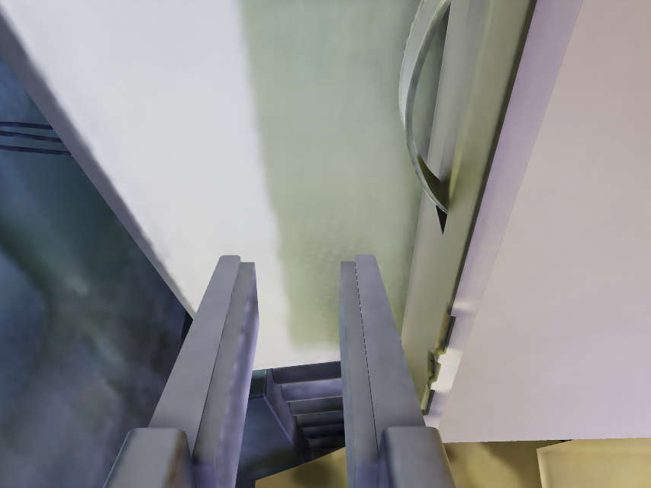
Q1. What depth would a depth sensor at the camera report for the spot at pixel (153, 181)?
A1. ~23.6 cm

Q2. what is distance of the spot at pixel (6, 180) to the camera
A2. ~66.5 cm

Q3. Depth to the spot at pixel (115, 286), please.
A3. ~89.8 cm

